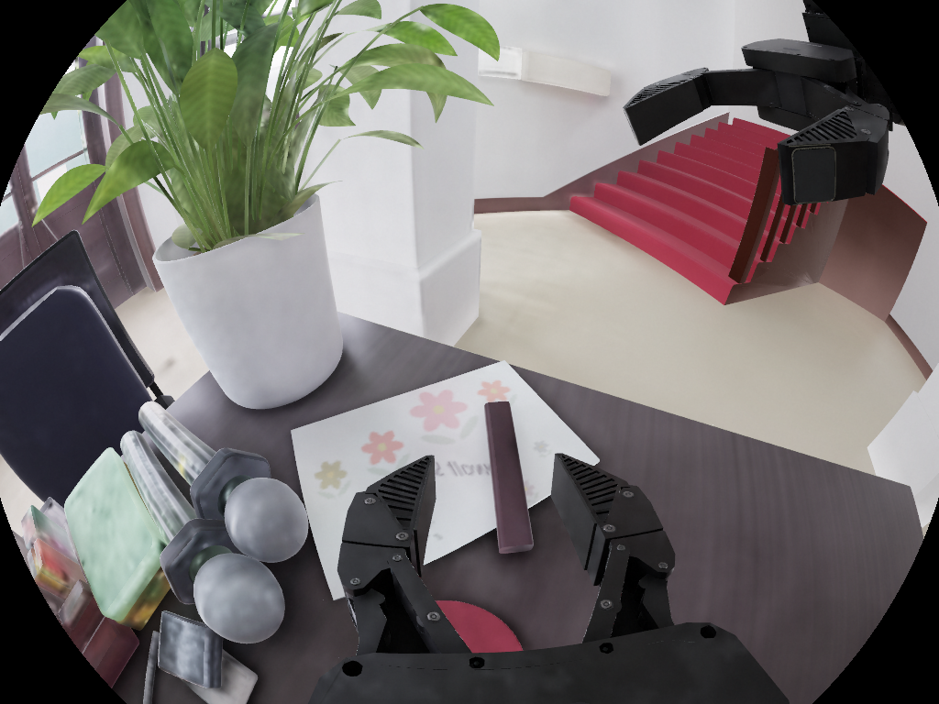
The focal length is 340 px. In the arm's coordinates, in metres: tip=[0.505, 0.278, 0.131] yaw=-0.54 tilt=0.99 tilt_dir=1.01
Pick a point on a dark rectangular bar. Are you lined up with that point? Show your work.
Dark rectangular bar: at (499, 416)
Spot straight below the gripper: (488, 507)
Offset right in the image ≈ 0.010 m
Offset up in the image ≈ 0.068 m
Image right, in the arm's axes = (cos(yaw), sin(yaw)) = (cos(-0.54), sin(-0.54)) = (0.858, -0.514)
Image up, in the arm's axes = (-sin(yaw), cos(yaw)) = (0.514, 0.858)
Move = offset right × image right + offset up × image up = 0.010 × (0.858, -0.514) + 0.068 × (0.514, 0.858) = (0.044, 0.053) m
Target = tip + move = (0.505, 0.278) + (0.044, 0.053) = (0.549, 0.331) m
Length of the move = √(0.044² + 0.053²) = 0.069 m
Lined up (within 0.02 m)? 0.069 ≥ 0.02, so no
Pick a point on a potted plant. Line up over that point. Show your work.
Potted plant: at (229, 258)
Spot straight below the gripper: (488, 507)
Offset right in the image ≈ -0.172 m
Offset up in the image ≈ 0.082 m
Image right, in the arm's axes = (cos(yaw), sin(yaw)) = (cos(-0.54), sin(-0.54)) = (0.858, -0.514)
Image up, in the arm's axes = (-sin(yaw), cos(yaw)) = (0.514, 0.858)
Move = offset right × image right + offset up × image up = -0.172 × (0.858, -0.514) + 0.082 × (0.514, 0.858) = (-0.105, 0.159) m
Target = tip + move = (0.505, 0.278) + (-0.105, 0.159) = (0.400, 0.437) m
Length of the move = √((-0.105)² + 0.159²) = 0.191 m
Already lined up (within 0.02 m)? 0.191 ≥ 0.02, so no
